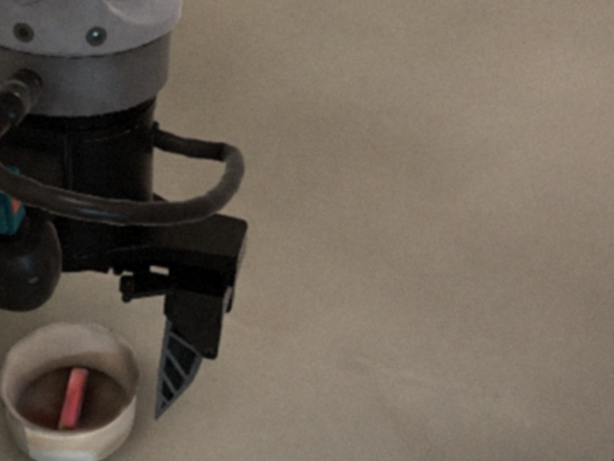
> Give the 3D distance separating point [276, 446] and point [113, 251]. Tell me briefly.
Somewhere around 145 mm.
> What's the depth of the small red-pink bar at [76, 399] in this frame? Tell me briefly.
Maybe 472 mm.
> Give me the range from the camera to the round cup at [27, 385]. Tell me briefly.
488 mm, roughly.
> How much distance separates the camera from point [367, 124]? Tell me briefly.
656 mm.
